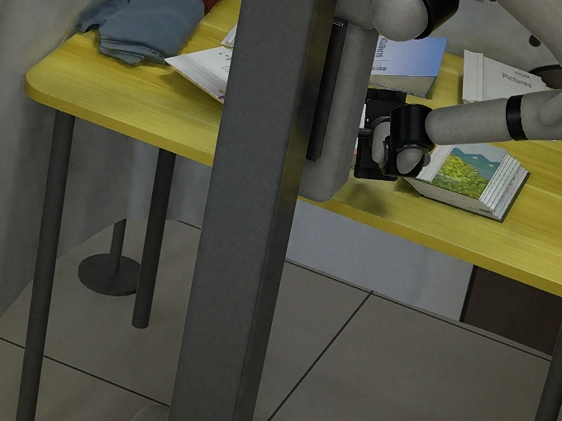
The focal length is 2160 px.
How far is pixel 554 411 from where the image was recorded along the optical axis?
10.926 ft

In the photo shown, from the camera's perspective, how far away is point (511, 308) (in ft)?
12.944

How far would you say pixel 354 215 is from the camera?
3.264 metres

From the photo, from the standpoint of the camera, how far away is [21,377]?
3737 millimetres

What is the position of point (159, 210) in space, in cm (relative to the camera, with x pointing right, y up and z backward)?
(-22.8, 0.1, -405.5)

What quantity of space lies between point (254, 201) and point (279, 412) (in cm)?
113.6

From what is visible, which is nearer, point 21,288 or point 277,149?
point 277,149

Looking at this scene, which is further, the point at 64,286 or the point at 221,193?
the point at 64,286

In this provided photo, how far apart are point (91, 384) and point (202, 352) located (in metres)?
0.934

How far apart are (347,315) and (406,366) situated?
18.7 cm

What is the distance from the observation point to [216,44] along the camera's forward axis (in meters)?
3.642

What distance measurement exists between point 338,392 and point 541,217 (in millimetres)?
914

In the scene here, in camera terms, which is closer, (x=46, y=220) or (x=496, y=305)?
(x=46, y=220)

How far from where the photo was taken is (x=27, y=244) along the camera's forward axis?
12.520 feet

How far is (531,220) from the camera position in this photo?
130.35 inches

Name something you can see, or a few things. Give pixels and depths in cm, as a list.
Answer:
- blue folded cloth [156, 11]: 358.8 cm

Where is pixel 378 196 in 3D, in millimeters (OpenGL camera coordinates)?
(148, 21, -3296)

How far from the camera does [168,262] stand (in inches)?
173.80
